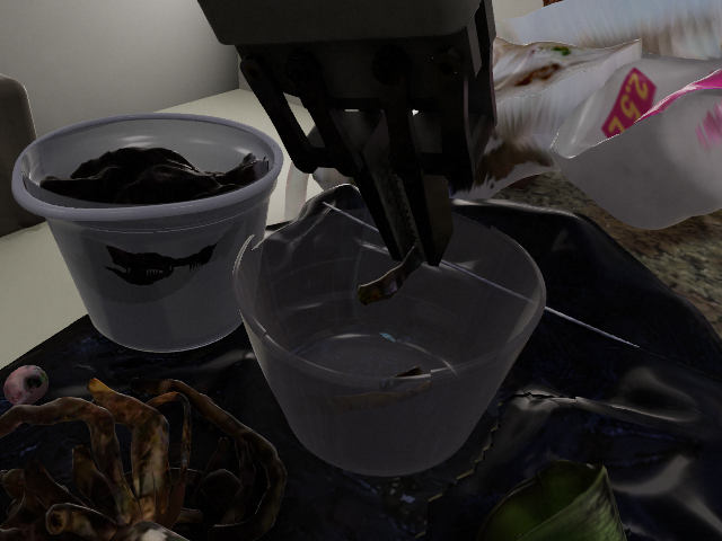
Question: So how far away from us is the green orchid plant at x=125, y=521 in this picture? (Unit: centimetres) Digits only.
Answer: 22.1

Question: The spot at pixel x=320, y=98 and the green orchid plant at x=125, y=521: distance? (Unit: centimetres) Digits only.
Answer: 16.8

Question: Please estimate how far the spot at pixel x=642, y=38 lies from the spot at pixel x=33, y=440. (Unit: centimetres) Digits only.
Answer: 42.3

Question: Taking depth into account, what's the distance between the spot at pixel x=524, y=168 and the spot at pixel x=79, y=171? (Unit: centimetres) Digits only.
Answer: 32.2

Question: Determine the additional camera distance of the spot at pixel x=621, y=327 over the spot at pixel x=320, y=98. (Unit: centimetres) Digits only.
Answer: 18.2

